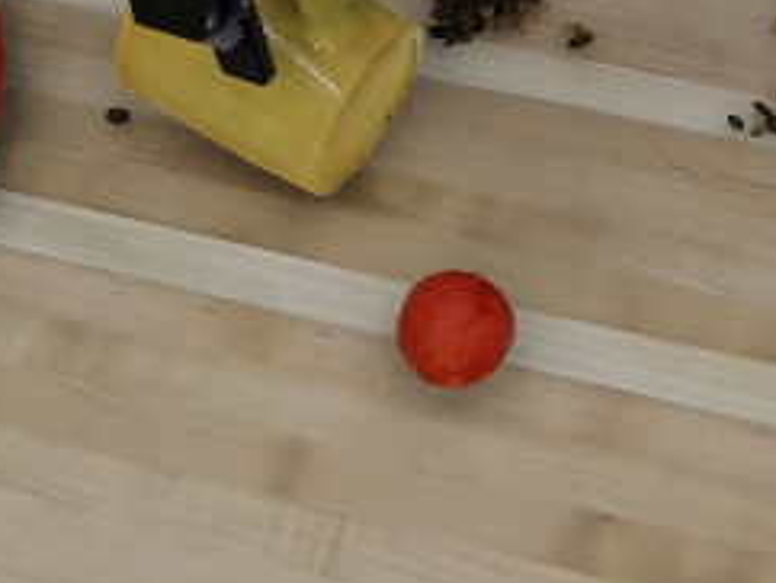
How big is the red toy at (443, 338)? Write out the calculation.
Actual size ~ 4.5 cm
Opposite edges: (412, 371), (496, 286)
Apparent size = sqrt((496 - 412)**2 + (371 - 286)**2) = 120 px
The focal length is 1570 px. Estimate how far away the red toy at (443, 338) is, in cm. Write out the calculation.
Distance = focal length * actual size / apparent size = 1570 * 4.5 / 120 = 58.9 cm
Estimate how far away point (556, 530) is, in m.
0.582
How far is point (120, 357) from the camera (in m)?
0.627
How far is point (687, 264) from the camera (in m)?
0.639
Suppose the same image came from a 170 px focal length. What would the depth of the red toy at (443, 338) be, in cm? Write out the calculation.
Distance = focal length * actual size / apparent size = 170 * 4.5 / 120 = 6.4 cm
